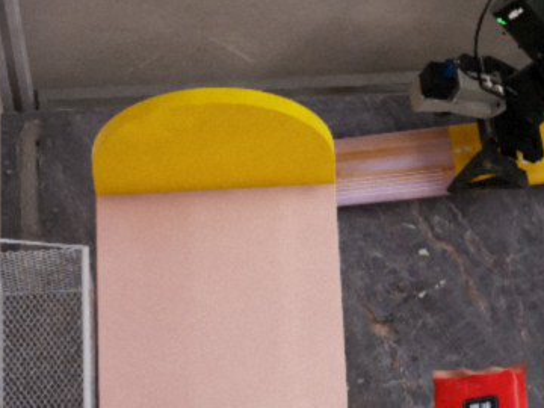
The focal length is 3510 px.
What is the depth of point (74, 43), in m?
3.584
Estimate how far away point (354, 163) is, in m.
3.531
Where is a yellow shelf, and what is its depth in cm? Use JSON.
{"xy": [225, 194], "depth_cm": 307.6}
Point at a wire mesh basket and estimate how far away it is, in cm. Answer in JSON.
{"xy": [89, 357], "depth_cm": 299.2}
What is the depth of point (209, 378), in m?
2.980
